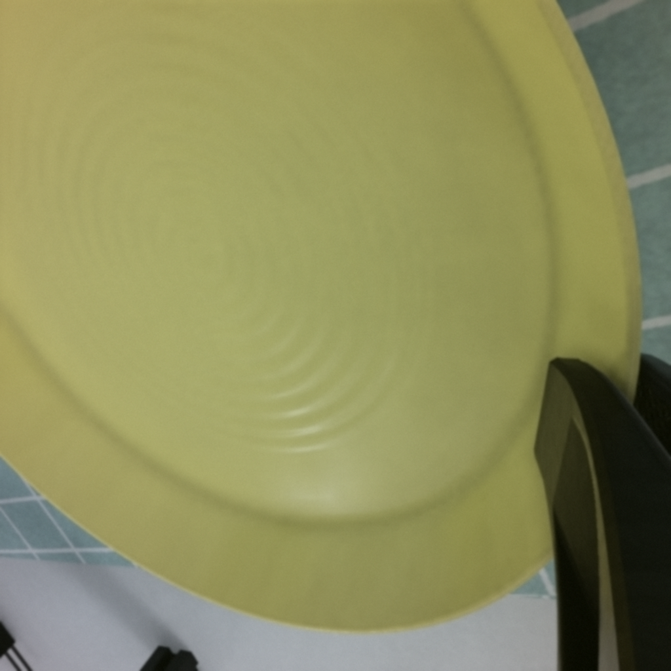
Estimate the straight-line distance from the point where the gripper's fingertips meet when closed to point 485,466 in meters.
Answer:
0.04

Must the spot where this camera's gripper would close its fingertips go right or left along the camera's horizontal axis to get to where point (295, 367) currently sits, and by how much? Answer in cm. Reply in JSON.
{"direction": "left", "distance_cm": 5.1}

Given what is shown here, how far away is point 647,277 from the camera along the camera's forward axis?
0.19 m

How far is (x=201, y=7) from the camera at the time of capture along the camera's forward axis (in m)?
0.13

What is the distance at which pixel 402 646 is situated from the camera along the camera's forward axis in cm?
32.7

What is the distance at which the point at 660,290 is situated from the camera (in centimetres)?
18.9

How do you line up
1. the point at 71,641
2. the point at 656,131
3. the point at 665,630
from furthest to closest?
the point at 71,641
the point at 656,131
the point at 665,630

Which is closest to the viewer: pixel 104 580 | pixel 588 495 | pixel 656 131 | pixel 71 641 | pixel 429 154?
pixel 588 495

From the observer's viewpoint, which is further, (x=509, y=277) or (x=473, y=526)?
(x=473, y=526)

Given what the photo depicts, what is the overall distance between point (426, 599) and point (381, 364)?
2.07 inches

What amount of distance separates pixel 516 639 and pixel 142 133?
9.60 inches

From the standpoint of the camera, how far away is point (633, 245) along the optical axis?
93 mm

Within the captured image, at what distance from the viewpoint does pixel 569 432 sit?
4.05 inches

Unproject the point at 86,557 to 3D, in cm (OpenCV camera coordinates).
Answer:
(-14.8, 13.3, 42.6)

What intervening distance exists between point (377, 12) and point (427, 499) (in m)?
0.10

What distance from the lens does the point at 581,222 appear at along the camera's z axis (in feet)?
0.35

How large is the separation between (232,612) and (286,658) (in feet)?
0.12

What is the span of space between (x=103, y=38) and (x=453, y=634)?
26.6cm

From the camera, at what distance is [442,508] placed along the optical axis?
6.33 inches

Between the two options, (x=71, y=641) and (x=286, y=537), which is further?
(x=71, y=641)

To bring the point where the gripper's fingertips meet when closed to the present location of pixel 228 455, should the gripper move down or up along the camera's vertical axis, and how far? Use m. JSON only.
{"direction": "down", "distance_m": 0.022}

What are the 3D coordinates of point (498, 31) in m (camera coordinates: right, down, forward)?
(0.024, -0.044, 0.103)

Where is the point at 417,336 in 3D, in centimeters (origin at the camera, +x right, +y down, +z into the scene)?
(1.6, 0.0, 14.3)

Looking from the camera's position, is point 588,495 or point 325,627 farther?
point 325,627

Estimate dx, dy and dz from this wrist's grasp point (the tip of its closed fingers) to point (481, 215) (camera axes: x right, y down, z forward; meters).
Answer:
(-0.017, -0.031, 0.006)

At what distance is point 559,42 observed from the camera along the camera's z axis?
85mm

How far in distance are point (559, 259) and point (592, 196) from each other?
0.84 inches
